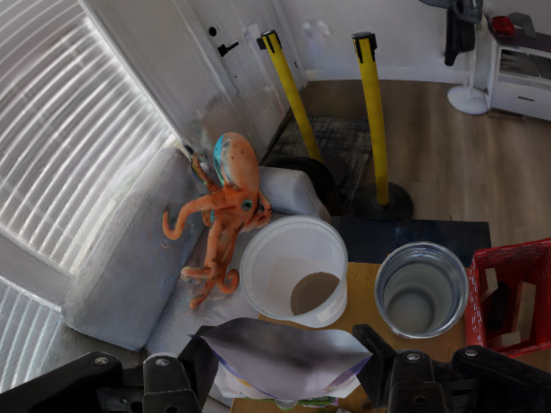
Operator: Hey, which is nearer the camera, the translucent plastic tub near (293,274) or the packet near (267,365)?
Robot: The packet
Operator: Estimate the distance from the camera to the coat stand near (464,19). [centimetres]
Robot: 112.2 centimeters
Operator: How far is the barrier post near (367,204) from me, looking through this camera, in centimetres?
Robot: 147.2 centimeters
